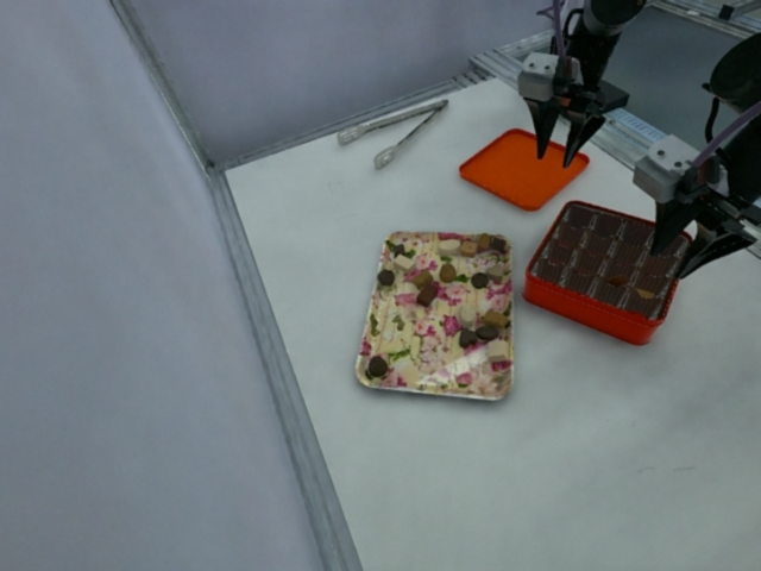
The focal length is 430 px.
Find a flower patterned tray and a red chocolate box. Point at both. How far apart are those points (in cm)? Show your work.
Flower patterned tray: pixel (423, 358), depth: about 62.1 cm
Red chocolate box: pixel (591, 319), depth: about 60.6 cm
Offset across the image: about 24.1 cm
Depth offset = 62.1 - 60.6 = 1.5 cm
Distance = sqrt(offset across the image^2 + depth offset^2) = sqrt(24.1^2 + 1.5^2) = 24.1 cm
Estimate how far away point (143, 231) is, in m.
0.392
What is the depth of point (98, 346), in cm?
23.1
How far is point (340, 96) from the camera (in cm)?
109.7
